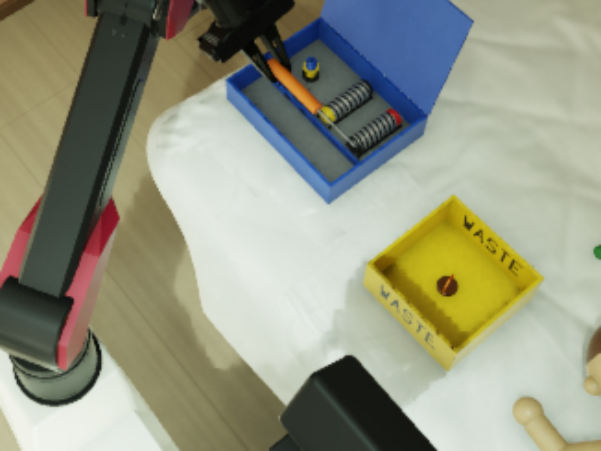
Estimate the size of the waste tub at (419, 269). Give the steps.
True size ~ 13.3 cm
Edge pixels: (405, 232), (498, 327)
Size in the image = sqrt((498 - 405)**2 + (327 - 232)**2) = 133 px
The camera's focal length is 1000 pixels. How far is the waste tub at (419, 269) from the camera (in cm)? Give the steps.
Depth = focal length * true size / size in the image = 1000 * 13.3 / 133 = 100.0 cm
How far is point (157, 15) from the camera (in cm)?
86.4
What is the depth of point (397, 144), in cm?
116.2
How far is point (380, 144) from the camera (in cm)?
119.0
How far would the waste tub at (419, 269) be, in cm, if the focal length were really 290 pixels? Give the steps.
Depth = focal length * true size / size in the image = 290 * 13.3 / 133 = 29.0 cm
